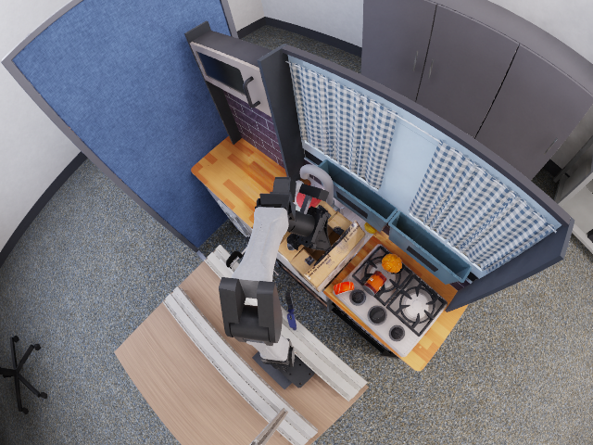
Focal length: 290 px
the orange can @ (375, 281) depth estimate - 797 millimetres
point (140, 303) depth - 1484 millimetres
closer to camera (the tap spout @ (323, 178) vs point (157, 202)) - the tap spout @ (323, 178)
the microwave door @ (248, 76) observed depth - 643 millimetres
